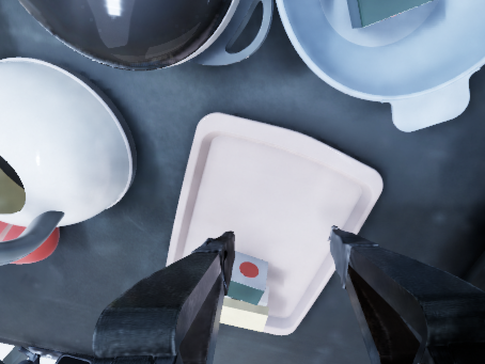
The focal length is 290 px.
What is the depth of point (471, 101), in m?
0.20
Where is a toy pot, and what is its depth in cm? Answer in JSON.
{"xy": [245, 1], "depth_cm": 13.6}
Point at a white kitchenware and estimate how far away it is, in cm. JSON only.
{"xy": [5, 127], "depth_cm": 16.1}
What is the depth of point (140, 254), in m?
0.29
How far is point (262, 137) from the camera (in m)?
0.20
